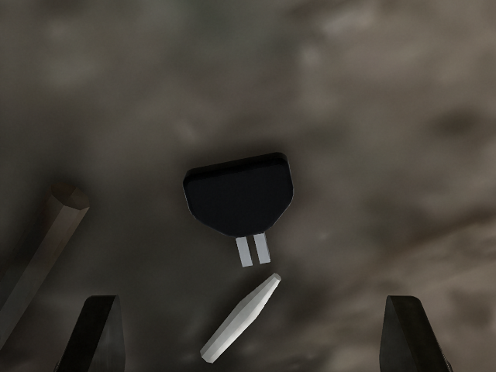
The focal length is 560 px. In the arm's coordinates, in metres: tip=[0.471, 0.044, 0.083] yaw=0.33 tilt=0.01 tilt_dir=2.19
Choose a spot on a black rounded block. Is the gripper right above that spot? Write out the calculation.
Black rounded block: pixel (225, 205)
Going straight down, the gripper lands at: (250, 195)
Offset right in the picture ≈ -0.010 m
Offset up in the picture ≈ -0.004 m
Picture right, in the arm's axes = (cos(yaw), sin(yaw)) = (cos(0.33), sin(0.33)) = (0.946, 0.324)
Picture up, in the arm's axes = (-sin(yaw), cos(yaw)) = (-0.324, 0.946)
Move = offset right · picture right + offset up · picture up = -0.010 · (0.946, 0.324) + (-0.004) · (-0.324, 0.946) = (-0.008, -0.007) m
New position = tip + move = (0.471, 0.044) + (-0.008, -0.007) = (0.463, 0.037) m
Distance to move = √((-0.008)² + (-0.007)²) = 0.011 m
Lined up (within 0.02 m)? 0.011 < 0.02, so yes
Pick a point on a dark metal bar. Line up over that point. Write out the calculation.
Dark metal bar: pixel (50, 213)
Going straight down, the gripper lands at: (250, 195)
Offset right in the picture ≈ -0.072 m
Offset up in the picture ≈ -0.004 m
Picture right, in the arm's axes = (cos(yaw), sin(yaw)) = (cos(0.33), sin(0.33)) = (0.946, 0.324)
Picture up, in the arm's axes = (-sin(yaw), cos(yaw)) = (-0.324, 0.946)
Move = offset right · picture right + offset up · picture up = -0.072 · (0.946, 0.324) + (-0.004) · (-0.324, 0.946) = (-0.067, -0.027) m
New position = tip + move = (0.471, 0.044) + (-0.067, -0.027) = (0.404, 0.017) m
Distance to move = √((-0.067)² + (-0.027)²) = 0.072 m
Lined up already (within 0.02 m)? 0.072 ≥ 0.02, so no
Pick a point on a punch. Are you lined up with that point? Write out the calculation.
Punch: pixel (221, 337)
Going straight down, the gripper lands at: (250, 195)
Offset right in the picture ≈ -0.013 m
Offset up in the picture ≈ -0.065 m
Picture right, in the arm's axes = (cos(yaw), sin(yaw)) = (cos(0.33), sin(0.33)) = (0.946, 0.324)
Picture up, in the arm's axes = (-sin(yaw), cos(yaw)) = (-0.324, 0.946)
Move = offset right · picture right + offset up · picture up = -0.013 · (0.946, 0.324) + (-0.065) · (-0.324, 0.946) = (0.009, -0.066) m
New position = tip + move = (0.471, 0.044) + (0.009, -0.066) = (0.480, -0.022) m
Distance to move = √(0.009² + (-0.066)²) = 0.067 m
Lined up (within 0.02 m)? 0.067 ≥ 0.02, so no
